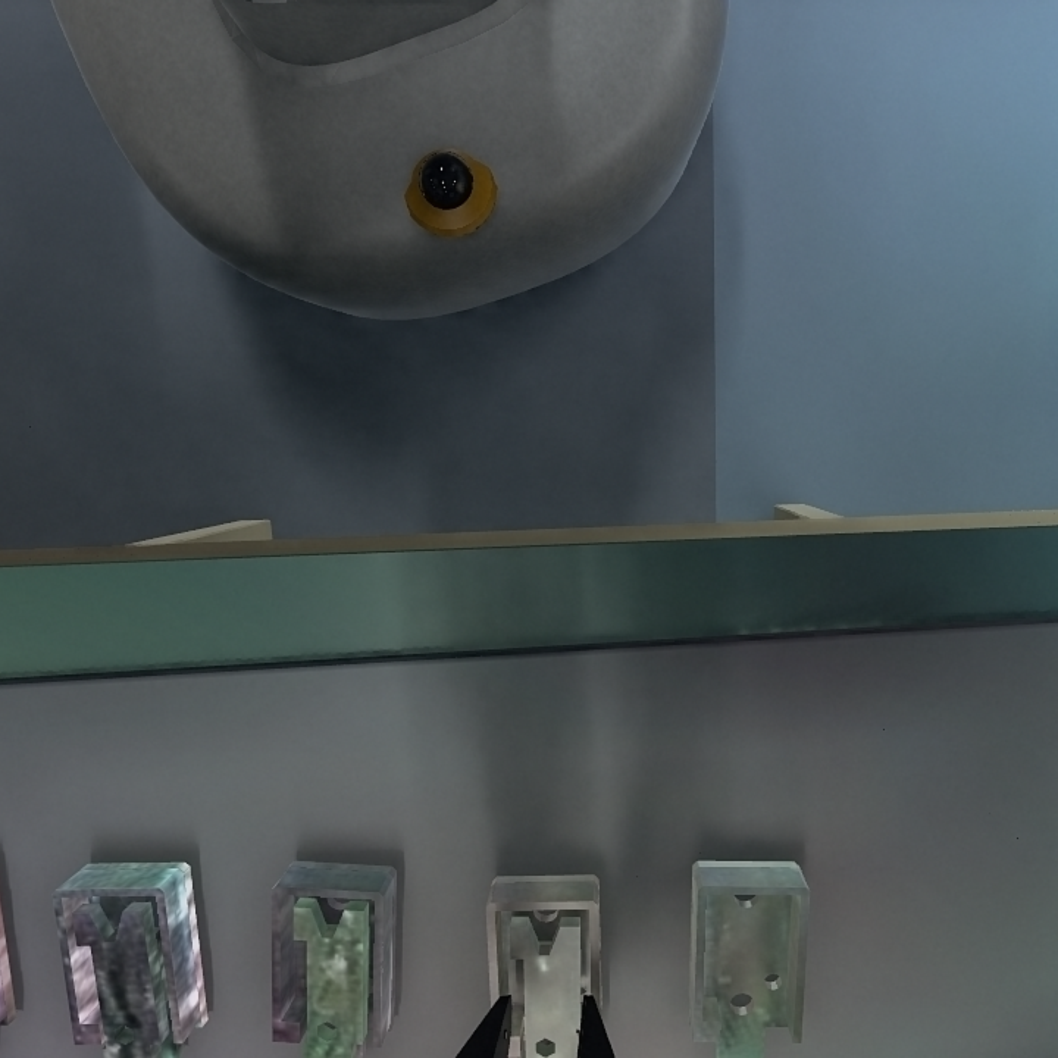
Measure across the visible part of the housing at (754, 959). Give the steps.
Physical size ≈ 2.0 cm
Endpoints: (689, 957), (806, 961)
Apparent size = sqrt((806 - 689)^2 + (961 - 957)^2) = 117 px
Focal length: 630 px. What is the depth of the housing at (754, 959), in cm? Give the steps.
Depth = focal length * physical size / apparent size = 630 * 2.0 / 117 = 10.8 cm
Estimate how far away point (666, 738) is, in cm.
10.8
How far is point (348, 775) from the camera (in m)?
0.109
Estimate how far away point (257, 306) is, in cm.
77.5
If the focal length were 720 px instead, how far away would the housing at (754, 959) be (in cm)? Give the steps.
Depth = focal length * physical size / apparent size = 720 * 2.0 / 117 = 12.3 cm
